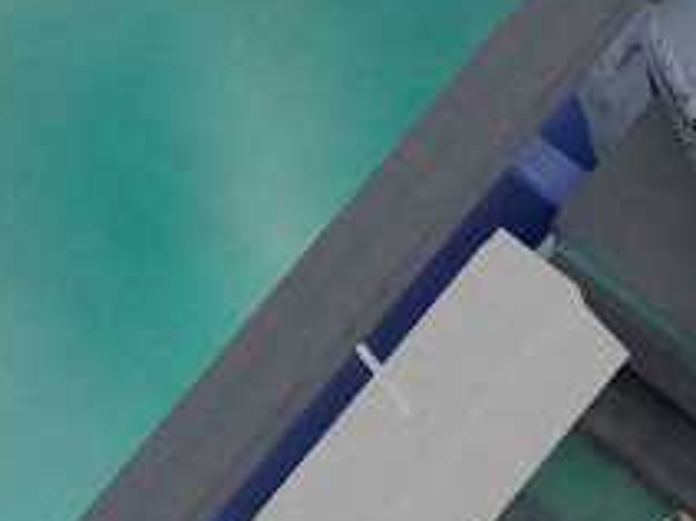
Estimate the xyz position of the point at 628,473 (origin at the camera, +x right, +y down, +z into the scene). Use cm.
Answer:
(31.2, 23.6, 241.3)

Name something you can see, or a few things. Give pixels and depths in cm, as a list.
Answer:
- foam parts tray (634, 433): 233.2 cm

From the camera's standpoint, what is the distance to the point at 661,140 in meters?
2.406

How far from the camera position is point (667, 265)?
7.759 feet

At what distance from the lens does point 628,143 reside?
2.413 meters

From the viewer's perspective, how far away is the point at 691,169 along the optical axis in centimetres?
239.0

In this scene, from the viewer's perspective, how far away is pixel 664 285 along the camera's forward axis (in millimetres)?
2360

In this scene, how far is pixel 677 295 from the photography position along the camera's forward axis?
2354 mm

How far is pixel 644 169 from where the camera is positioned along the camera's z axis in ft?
7.876

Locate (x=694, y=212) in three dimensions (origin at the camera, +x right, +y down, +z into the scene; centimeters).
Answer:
(38.3, -5.3, 237.6)

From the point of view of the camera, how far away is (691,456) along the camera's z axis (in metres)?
2.313
